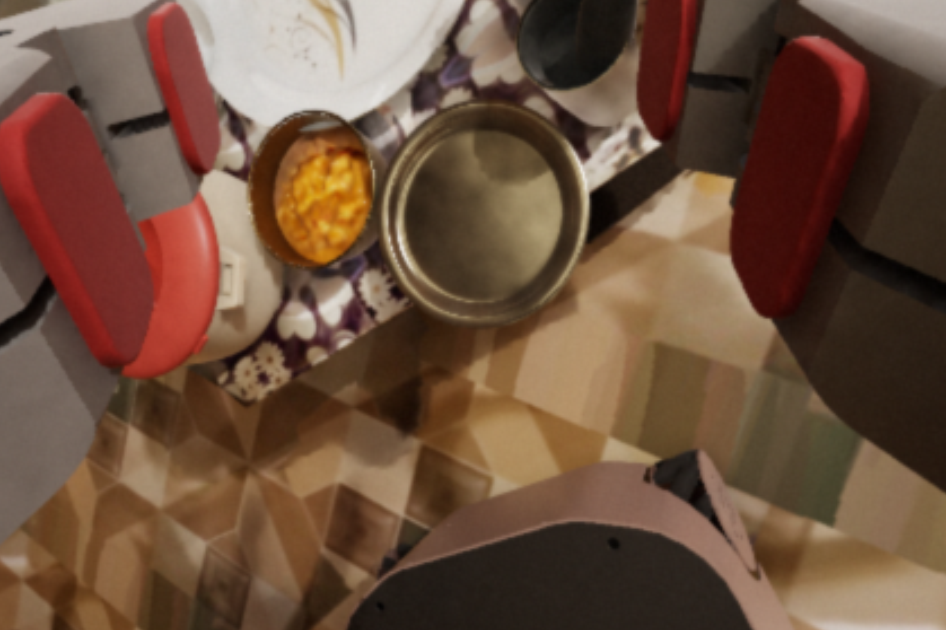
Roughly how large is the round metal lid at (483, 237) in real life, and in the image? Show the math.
Physical size ~ 15.0 cm
Endpoints: (483, 99), (483, 329)
Size in pixels = 329 - 99 = 230 px
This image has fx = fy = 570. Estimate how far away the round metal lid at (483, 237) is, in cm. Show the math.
Distance from the camera = focal length * physical size / size in pixels = 570 * 15.0 / 230 = 37.2 cm
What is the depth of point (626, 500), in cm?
62.2
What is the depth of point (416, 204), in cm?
40.2
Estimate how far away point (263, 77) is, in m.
0.51
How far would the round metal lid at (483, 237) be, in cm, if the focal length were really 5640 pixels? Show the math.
Distance from the camera = focal length * physical size / size in pixels = 5640 * 15.0 / 230 = 367.8 cm
